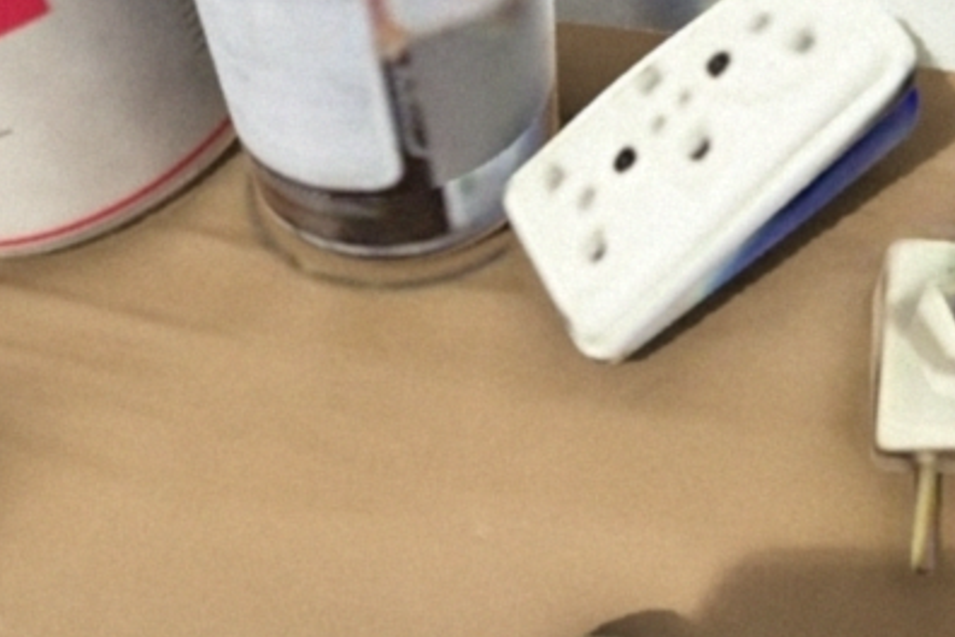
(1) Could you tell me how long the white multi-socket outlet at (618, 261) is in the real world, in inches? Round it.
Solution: ~3 in.
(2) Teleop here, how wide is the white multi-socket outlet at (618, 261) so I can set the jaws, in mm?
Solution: ~40 mm.
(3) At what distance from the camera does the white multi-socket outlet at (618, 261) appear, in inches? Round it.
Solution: ~7 in.
